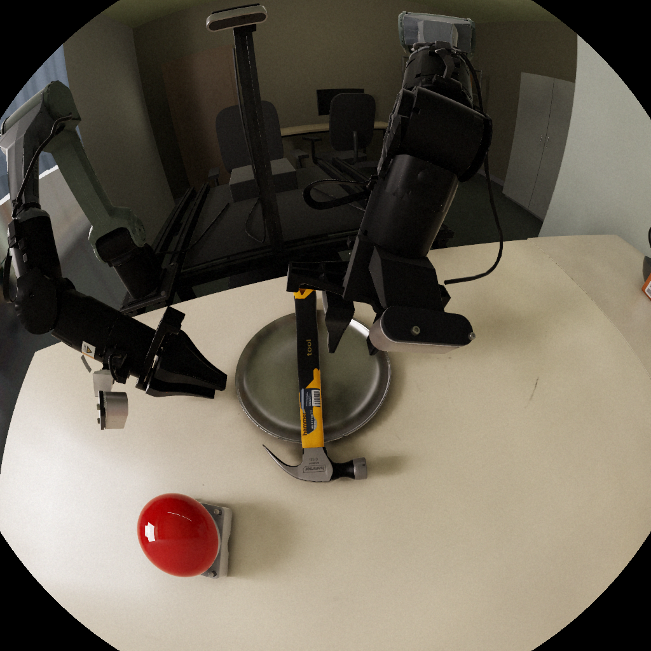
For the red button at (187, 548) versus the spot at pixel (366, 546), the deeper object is the spot at pixel (366, 546).
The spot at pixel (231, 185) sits 76cm from the camera.
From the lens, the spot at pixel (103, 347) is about 19cm away.
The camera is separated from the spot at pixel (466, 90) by 11cm.
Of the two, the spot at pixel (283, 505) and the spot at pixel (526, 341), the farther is the spot at pixel (526, 341).
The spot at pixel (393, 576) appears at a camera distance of 17cm.
